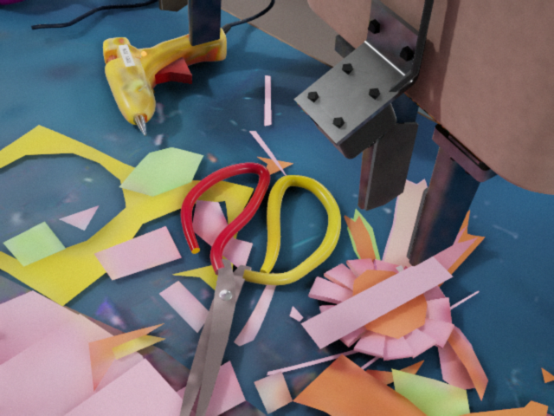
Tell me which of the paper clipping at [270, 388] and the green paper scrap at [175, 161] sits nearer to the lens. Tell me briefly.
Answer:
the paper clipping
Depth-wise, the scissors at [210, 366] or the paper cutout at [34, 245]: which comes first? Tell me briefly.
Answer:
The scissors is closest.
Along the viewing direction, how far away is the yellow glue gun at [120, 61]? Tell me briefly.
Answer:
It's about 53.2 cm away.
